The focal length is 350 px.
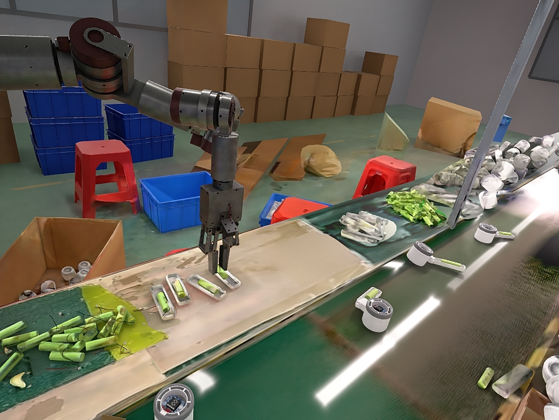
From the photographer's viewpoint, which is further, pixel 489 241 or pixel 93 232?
pixel 93 232

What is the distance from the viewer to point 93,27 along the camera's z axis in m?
0.699

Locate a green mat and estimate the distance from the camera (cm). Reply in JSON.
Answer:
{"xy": [40, 381], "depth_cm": 56.7}

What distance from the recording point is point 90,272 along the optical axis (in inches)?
56.32

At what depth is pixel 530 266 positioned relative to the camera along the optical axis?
1.122m

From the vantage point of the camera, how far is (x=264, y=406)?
590 millimetres

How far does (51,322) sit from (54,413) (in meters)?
0.199

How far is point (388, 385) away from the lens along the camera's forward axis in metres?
0.658

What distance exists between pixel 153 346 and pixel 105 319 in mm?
117

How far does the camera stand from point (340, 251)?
1039mm

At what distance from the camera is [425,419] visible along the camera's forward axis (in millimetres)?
606

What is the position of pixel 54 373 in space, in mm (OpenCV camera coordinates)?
(-376, 272, 583)

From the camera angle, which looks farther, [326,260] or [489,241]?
[489,241]

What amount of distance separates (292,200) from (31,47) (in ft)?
4.719

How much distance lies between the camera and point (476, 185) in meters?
1.695

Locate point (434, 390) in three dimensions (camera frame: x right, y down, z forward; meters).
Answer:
(0.294, 0.341, 0.661)

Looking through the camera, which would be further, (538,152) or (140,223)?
(140,223)

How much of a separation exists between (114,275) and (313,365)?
0.498 meters
